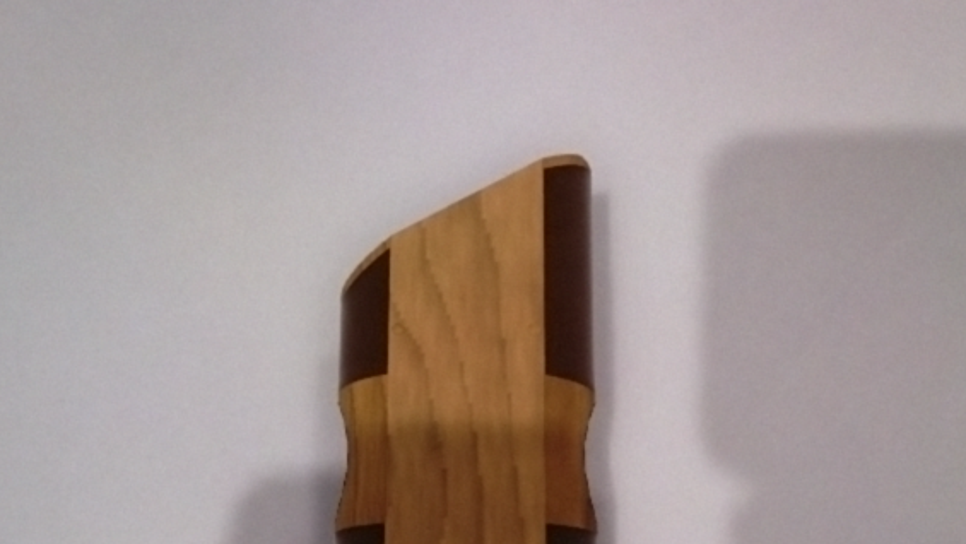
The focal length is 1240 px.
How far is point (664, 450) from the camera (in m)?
0.16
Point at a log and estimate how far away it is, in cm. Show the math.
Position in the image: (445, 459)
Edge pixels: (335, 527), (596, 527)
Size in pixels = 596 − 335 = 261 px
Real size ≈ 2.8 cm
Depth = focal length × real size ÷ size in pixels = 1240 × 2.8 ÷ 261 = 13.3 cm
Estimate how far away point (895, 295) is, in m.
0.16
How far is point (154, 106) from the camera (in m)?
0.17
